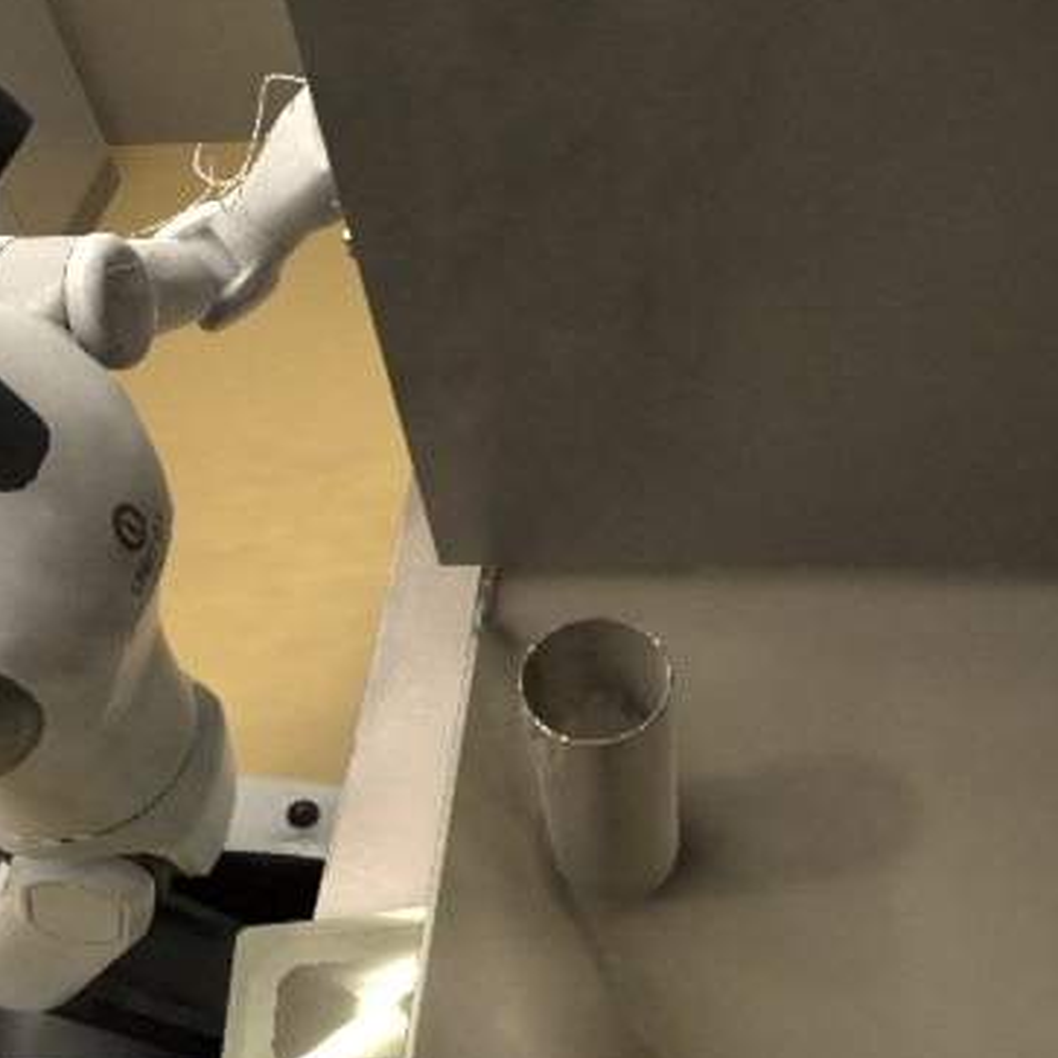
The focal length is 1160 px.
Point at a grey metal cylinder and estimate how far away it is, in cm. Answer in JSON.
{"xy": [584, 700], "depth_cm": 40.7}
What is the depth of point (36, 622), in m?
0.773
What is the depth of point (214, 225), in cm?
119.9
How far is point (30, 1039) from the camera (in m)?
1.625
